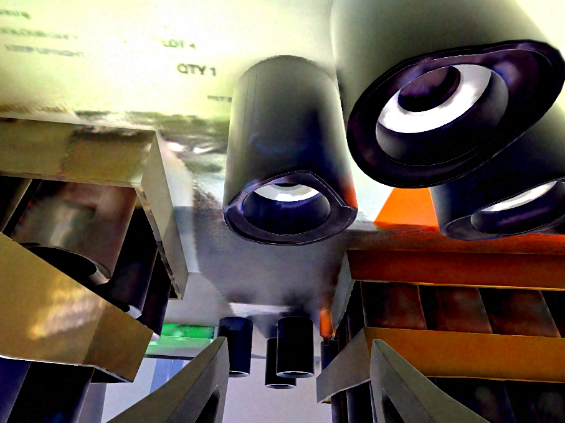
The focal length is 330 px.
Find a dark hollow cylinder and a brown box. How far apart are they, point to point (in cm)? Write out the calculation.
Dark hollow cylinder: at (299, 134), depth ~ 20.7 cm
Brown box: at (4, 318), depth ~ 21.0 cm
Gap across the image ~ 21.8 cm
Depth gap = 21.0 - 20.7 = 0.3 cm
Straight-line distance = sqrt(gap across the image**2 + depth gap**2) = sqrt(21.8**2 + 0.3**2) = 21.8 cm
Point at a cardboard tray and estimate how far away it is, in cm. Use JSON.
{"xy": [132, 157], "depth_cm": 29.2}
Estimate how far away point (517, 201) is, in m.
0.250
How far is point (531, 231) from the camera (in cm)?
24.4
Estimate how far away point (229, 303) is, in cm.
70.4
